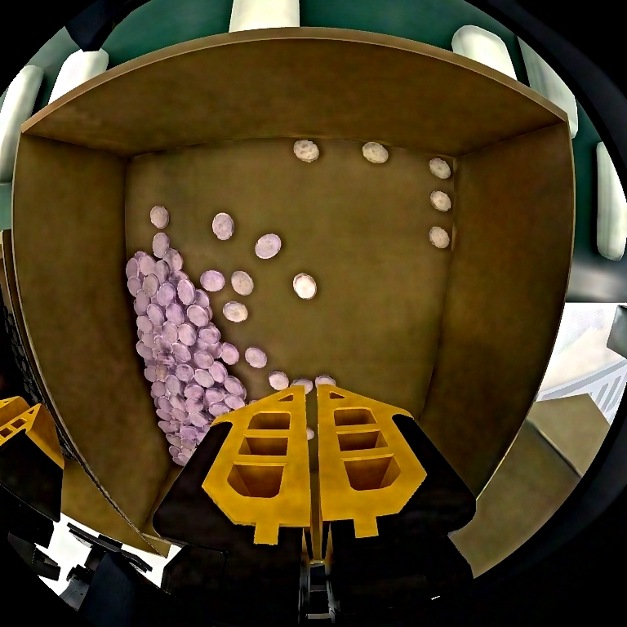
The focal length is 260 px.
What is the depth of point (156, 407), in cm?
14.2
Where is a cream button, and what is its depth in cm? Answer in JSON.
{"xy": [380, 153], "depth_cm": 10.1}
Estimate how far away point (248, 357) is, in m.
0.13
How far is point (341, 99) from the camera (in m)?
0.06
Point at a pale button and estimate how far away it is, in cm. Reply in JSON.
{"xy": [265, 249], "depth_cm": 11.3}
